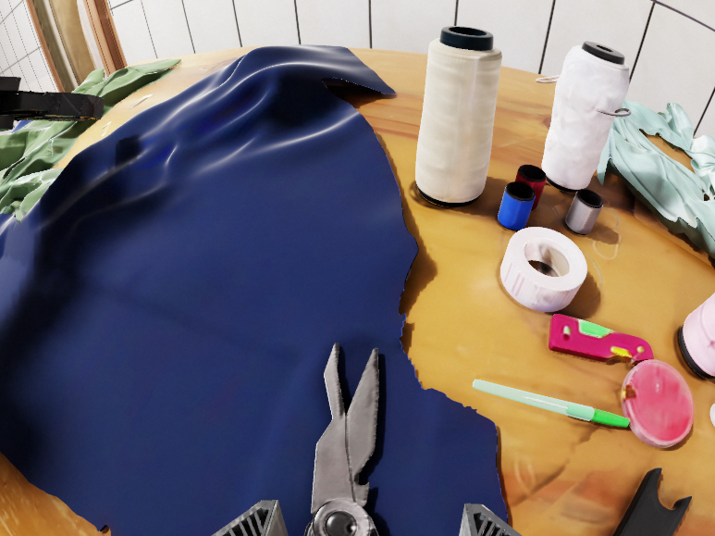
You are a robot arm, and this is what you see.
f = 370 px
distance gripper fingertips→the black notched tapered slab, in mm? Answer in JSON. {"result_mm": 141}
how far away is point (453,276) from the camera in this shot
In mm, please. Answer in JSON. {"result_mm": 233}
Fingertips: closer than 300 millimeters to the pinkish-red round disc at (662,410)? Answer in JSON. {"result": true}
